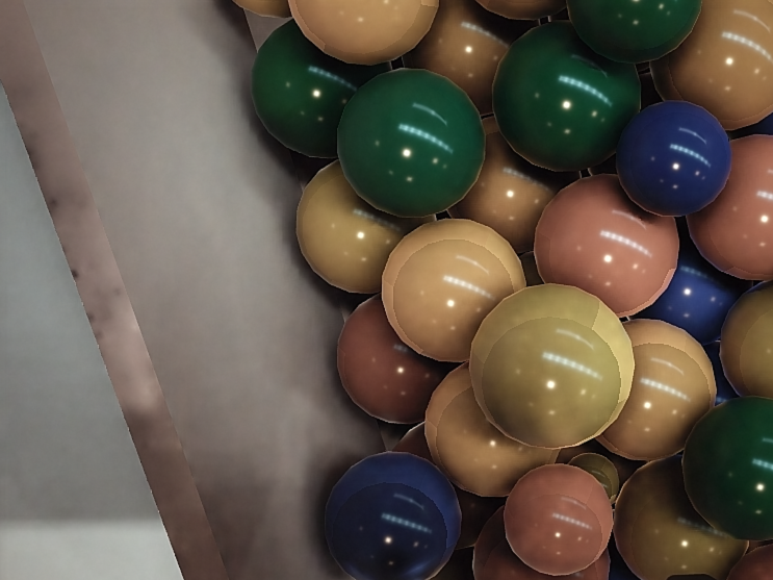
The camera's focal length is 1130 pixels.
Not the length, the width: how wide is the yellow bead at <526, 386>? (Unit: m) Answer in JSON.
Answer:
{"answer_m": 0.018}
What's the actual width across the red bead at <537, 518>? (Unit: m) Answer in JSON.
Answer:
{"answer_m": 0.012}
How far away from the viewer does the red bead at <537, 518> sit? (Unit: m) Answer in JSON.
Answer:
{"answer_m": 0.127}
